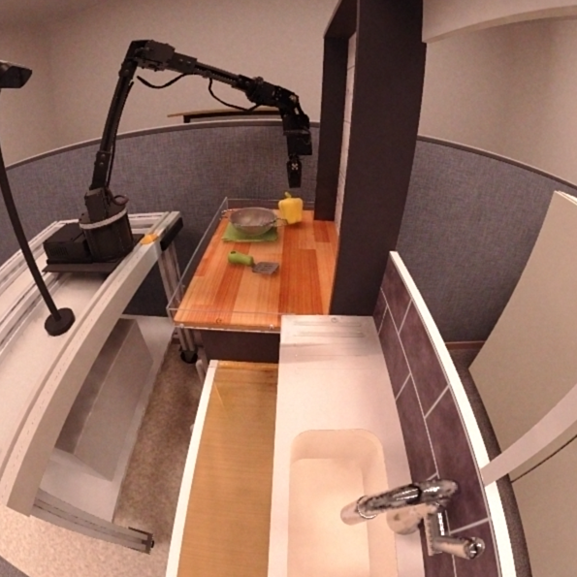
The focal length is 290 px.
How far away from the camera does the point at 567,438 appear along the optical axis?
14.83 inches

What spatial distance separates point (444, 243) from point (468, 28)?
2.377 ft

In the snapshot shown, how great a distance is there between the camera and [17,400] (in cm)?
25.0

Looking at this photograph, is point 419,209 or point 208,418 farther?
point 419,209

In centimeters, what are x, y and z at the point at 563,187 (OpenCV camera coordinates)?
(88.2, -32.5, 59.0)

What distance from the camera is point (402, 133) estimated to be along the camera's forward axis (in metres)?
0.220

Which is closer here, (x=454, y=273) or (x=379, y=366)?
(x=379, y=366)

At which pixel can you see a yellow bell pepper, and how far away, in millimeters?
(290,212), 574 millimeters

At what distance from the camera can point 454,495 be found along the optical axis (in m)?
0.102

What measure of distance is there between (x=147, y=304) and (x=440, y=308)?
0.994 metres

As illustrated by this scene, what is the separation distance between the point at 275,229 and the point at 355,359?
35.2cm

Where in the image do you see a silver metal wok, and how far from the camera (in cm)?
(240, 222), 57.8 cm

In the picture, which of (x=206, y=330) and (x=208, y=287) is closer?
(x=206, y=330)

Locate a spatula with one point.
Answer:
[235,256]

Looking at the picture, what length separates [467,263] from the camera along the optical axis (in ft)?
2.561

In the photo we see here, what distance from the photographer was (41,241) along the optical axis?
0.559 m

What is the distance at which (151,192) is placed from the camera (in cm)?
67.4

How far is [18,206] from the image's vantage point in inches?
26.08

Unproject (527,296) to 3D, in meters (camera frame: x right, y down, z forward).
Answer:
(0.652, 0.020, 0.606)

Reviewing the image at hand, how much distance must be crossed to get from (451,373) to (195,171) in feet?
2.225
